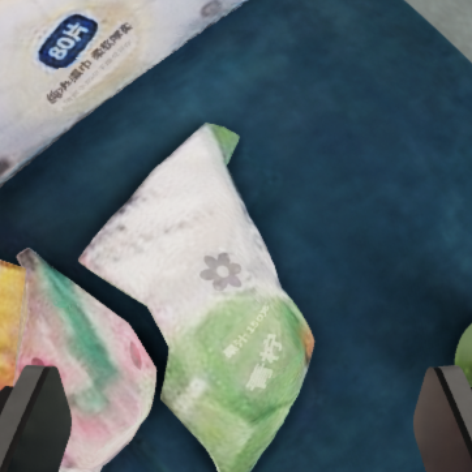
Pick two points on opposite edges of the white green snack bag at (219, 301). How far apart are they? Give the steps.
Actual size ≈ 14.9 cm
Edges: (146, 177), (286, 414)
Size in pixels = sqrt((286 - 146)^2 + (414 - 177)^2) = 275 px
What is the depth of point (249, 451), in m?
0.255
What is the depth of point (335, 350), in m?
0.285
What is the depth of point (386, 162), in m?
0.305
